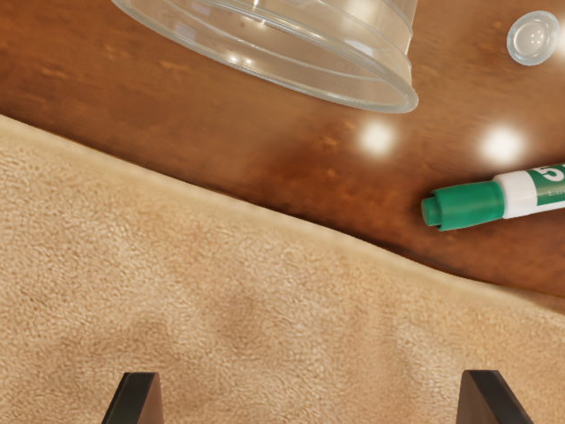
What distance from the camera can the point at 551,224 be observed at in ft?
0.714

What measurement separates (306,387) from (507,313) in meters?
0.090

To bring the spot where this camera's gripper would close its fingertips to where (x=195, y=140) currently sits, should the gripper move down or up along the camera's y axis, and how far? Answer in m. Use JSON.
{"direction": "up", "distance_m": 0.072}

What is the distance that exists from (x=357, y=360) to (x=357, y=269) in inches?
1.49

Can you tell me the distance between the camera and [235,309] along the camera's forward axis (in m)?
0.217

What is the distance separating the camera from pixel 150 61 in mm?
203

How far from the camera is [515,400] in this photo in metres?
0.109

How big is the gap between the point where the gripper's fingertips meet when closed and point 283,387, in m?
0.099

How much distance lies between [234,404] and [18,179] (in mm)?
129

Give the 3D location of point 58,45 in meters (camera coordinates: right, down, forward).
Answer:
(-0.086, -0.064, 0.201)

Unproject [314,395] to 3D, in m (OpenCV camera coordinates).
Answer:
(0.013, 0.077, 0.219)

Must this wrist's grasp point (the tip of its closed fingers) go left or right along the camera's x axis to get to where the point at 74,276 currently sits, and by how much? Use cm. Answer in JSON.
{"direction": "left", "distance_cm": 9.2}

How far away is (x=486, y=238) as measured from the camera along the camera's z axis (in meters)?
0.219

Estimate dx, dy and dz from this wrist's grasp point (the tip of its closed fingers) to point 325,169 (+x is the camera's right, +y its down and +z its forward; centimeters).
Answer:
(1.1, -6.0, 8.2)

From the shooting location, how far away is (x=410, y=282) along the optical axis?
0.717ft

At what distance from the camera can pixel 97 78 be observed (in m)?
0.204

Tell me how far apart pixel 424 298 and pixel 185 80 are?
0.130 metres

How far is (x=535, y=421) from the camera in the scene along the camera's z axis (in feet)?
0.723

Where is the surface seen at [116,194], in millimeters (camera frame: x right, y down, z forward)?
(-66, -7, 207)

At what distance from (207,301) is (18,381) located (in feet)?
0.296

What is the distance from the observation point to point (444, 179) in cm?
21.3

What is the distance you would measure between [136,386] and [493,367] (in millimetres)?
160
